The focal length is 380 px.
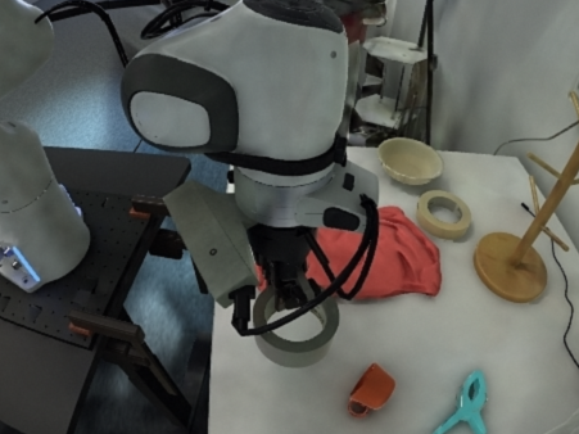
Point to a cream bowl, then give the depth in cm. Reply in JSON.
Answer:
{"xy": [411, 162], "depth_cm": 84.2}

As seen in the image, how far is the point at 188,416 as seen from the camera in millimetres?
1081

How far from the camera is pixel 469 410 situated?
1.399ft

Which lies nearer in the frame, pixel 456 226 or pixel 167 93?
pixel 167 93

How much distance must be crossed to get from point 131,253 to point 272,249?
32.5 centimetres

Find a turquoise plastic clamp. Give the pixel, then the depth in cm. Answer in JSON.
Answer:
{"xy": [473, 410], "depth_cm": 42.6}

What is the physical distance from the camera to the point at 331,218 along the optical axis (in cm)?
31.1

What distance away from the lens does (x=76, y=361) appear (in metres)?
0.44

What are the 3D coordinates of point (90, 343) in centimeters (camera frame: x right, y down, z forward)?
(-28.1, 17.2, 45.3)

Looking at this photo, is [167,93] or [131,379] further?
[131,379]

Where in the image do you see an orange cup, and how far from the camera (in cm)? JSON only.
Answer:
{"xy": [367, 390], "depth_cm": 42.7}

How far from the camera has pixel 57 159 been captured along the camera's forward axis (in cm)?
76.6

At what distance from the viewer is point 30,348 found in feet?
1.47

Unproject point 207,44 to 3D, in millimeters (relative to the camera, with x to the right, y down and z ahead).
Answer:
(-57, -116, 232)

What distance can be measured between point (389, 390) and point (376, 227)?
263 mm

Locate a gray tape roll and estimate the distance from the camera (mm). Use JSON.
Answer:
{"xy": [289, 356], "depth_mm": 404}

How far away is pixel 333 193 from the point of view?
1.002 ft

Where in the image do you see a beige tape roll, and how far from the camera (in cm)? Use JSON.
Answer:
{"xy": [430, 198], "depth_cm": 71.7}

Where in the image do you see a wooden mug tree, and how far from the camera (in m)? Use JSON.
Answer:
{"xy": [493, 258], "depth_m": 0.623}

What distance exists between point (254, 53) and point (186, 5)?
0.261ft

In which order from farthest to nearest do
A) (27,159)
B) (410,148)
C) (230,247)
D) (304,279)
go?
(410,148) > (27,159) > (304,279) > (230,247)

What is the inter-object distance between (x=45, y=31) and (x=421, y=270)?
676mm

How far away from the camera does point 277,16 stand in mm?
207
